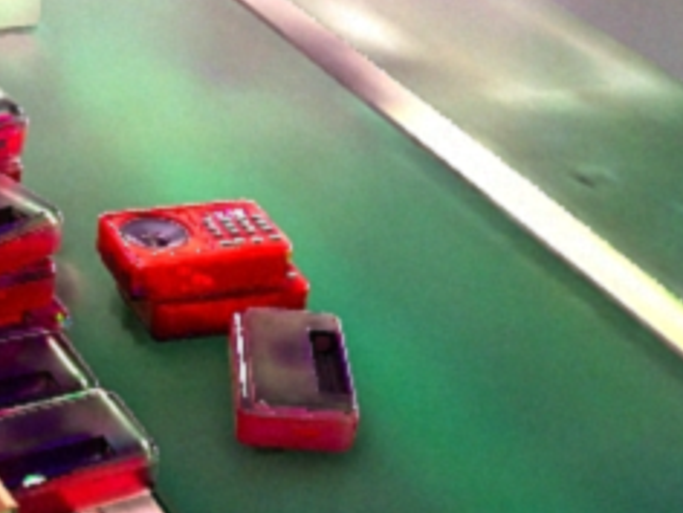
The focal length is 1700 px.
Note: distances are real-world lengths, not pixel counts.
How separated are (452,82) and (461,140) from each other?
4.83 inches

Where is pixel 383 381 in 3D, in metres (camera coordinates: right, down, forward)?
(0.027, 0.080, 1.105)

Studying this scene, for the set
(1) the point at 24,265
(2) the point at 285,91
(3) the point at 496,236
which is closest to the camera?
(1) the point at 24,265

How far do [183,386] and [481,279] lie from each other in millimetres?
276

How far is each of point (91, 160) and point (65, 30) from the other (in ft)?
0.856

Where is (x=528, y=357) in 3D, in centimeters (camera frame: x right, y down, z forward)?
(12.4, 6.7, 115.8)

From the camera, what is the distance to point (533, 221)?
1321mm

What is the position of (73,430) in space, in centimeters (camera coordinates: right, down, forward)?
(-14.8, 9.6, 93.4)

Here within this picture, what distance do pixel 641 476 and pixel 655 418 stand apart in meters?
0.069

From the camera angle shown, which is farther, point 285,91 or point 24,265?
point 285,91

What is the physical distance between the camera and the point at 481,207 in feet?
4.410

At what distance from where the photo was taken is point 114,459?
0.918 meters

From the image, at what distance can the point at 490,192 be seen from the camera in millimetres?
1354

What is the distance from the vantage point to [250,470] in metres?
0.998

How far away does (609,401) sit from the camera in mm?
1127

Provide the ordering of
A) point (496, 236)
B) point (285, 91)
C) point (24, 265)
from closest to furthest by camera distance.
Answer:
point (24, 265) → point (496, 236) → point (285, 91)

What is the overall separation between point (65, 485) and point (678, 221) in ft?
2.067

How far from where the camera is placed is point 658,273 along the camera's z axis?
1.279 meters

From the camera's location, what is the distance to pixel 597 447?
107.8cm

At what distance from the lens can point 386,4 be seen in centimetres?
168.9

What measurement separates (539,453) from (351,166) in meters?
0.382

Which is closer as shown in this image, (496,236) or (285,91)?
(496,236)
